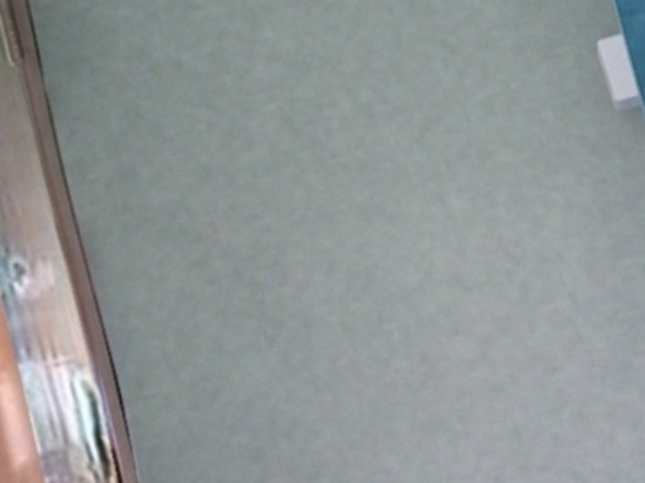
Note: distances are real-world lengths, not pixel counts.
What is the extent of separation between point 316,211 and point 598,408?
34.8cm

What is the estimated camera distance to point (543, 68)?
5308mm

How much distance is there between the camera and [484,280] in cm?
521.8

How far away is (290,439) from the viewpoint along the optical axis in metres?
5.165

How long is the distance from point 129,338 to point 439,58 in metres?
0.422

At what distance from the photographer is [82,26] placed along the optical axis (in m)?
5.367

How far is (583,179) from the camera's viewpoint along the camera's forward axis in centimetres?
525.4

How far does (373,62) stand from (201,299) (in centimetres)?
30.2

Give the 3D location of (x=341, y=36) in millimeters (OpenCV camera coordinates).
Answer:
(19, -204, 5340)

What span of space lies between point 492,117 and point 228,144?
26.2cm

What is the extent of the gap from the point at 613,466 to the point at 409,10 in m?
0.532

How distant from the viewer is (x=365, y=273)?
5.231 m

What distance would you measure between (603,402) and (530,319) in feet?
0.373

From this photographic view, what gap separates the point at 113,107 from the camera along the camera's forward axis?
17.478 ft

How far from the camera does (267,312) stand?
5.222 meters

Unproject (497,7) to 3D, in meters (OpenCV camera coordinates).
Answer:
(0.174, -0.232, 5.340)

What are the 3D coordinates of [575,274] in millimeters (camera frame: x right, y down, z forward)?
(245, 32, 5213)

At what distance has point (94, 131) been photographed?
5.318 meters
